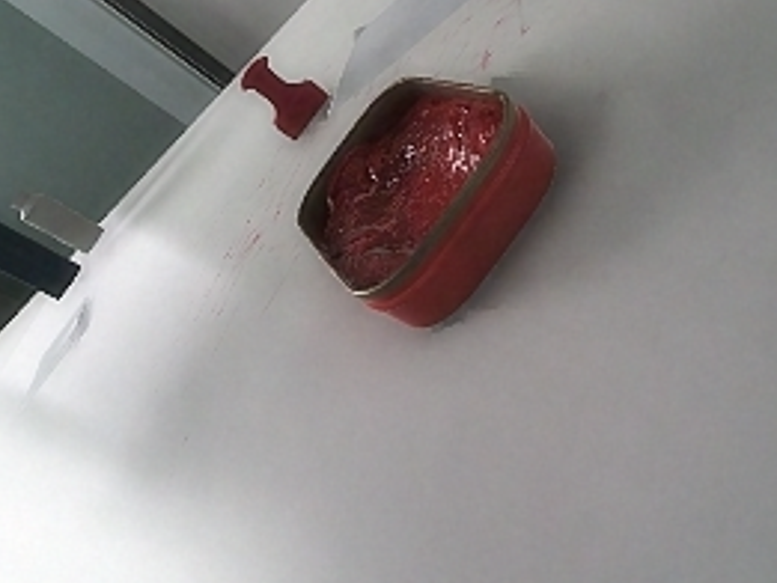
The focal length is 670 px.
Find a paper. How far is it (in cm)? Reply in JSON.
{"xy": [415, 28], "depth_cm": 41.4}
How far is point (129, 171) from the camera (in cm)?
194.2
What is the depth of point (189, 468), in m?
0.304
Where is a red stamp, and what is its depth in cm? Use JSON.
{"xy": [299, 99], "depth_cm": 47.3}
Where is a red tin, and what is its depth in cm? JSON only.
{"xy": [433, 150], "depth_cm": 28.0}
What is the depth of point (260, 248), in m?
0.407
